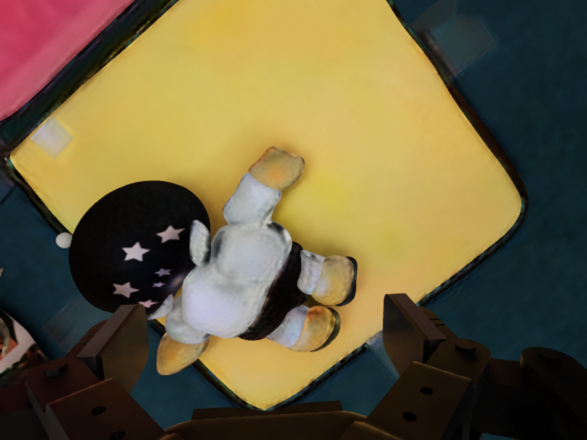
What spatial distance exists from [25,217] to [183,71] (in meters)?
0.160

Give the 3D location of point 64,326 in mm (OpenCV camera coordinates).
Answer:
(-181, 84, 317)

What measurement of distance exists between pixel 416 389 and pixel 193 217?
0.647 feet

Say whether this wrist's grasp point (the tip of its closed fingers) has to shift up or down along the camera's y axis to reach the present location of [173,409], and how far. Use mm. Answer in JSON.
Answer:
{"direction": "down", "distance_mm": 123}

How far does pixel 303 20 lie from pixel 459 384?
10.52 inches

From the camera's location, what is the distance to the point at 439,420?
6.9 cm

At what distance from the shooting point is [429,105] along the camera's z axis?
29.9 centimetres

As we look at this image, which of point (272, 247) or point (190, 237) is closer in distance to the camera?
point (190, 237)

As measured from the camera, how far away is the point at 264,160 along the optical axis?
0.271 m

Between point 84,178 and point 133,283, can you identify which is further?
point 84,178

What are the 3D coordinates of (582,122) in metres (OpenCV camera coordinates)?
(0.225, -0.076, 0.312)

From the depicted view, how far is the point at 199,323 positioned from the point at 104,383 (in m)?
0.187

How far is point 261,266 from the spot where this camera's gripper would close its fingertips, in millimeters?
112

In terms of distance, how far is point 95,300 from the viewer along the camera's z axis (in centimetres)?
23.2

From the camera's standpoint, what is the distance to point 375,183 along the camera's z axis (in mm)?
308

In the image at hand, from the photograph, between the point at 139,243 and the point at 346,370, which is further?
the point at 346,370

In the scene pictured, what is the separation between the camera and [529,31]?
11.66 inches

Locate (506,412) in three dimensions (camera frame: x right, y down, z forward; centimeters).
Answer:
(5.1, 4.6, 9.7)

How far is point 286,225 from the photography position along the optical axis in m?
0.310

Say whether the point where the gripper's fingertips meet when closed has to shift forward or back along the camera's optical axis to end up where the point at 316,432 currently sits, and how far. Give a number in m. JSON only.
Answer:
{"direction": "back", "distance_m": 0.075}

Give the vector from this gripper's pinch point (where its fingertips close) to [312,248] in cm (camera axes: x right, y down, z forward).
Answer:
(2.5, -1.4, 16.4)

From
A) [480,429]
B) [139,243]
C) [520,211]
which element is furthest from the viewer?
[520,211]

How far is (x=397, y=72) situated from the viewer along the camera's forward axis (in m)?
0.293

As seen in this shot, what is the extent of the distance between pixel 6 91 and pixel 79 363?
262mm

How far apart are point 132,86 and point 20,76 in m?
0.075

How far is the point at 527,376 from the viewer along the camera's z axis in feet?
0.315

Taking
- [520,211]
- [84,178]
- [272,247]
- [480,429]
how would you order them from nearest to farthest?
[480,429] → [272,247] → [84,178] → [520,211]
